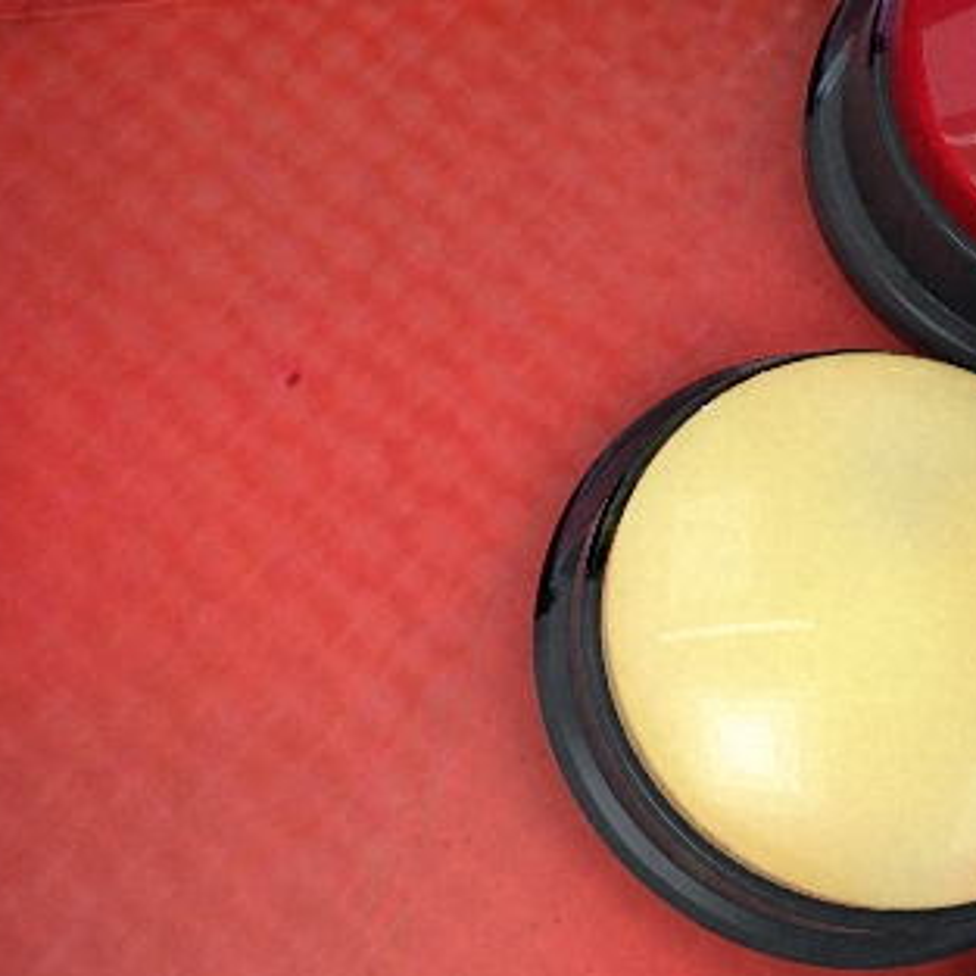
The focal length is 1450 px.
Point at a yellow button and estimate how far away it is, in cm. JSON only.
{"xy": [771, 687], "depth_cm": 17.4}
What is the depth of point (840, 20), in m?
0.228
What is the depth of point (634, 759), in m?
0.185
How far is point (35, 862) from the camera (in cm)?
21.0
